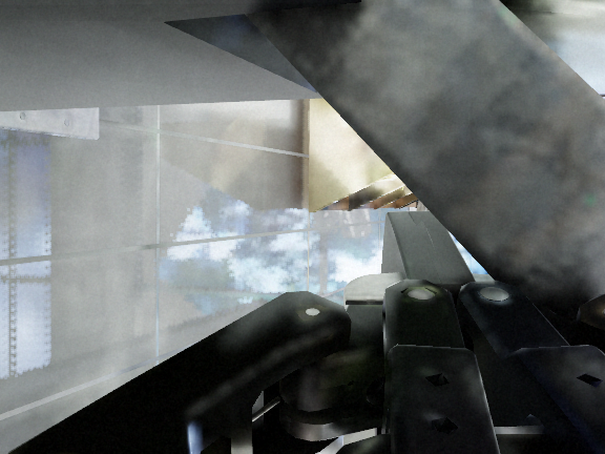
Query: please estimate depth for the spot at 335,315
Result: around 11.6 cm
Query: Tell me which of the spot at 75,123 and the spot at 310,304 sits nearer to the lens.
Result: the spot at 310,304
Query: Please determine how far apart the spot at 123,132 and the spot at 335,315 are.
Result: around 51.9 cm
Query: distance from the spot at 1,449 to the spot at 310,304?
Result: around 43.5 cm
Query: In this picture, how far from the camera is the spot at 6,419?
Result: around 48.3 cm
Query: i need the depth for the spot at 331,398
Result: around 11.7 cm
